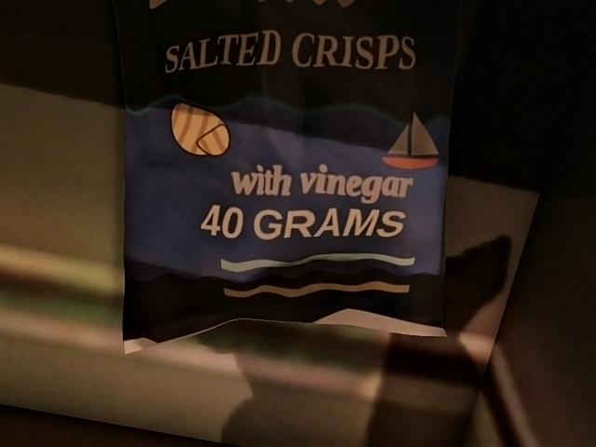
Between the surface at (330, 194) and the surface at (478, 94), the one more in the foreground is the surface at (330, 194).
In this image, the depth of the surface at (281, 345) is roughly 20.9 centimetres.
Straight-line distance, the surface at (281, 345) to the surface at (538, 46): 18.5 centimetres.
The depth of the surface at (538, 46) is 18.3 centimetres.
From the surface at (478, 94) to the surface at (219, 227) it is 13.1 centimetres.
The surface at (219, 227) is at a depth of 15.9 centimetres.
